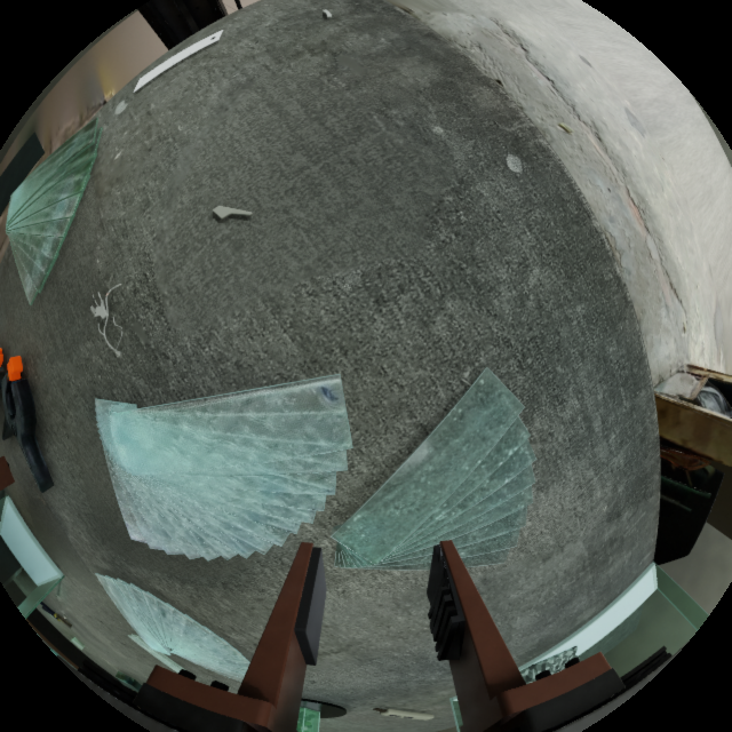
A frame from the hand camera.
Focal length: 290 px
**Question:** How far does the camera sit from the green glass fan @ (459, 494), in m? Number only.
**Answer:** 0.169

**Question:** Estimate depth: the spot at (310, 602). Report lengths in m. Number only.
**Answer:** 0.061

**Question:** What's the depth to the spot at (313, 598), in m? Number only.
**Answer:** 0.065

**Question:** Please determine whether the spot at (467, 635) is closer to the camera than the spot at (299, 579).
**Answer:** yes

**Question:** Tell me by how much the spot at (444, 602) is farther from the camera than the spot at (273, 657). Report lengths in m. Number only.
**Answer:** 0.020

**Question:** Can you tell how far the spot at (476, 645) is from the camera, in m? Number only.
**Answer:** 0.043

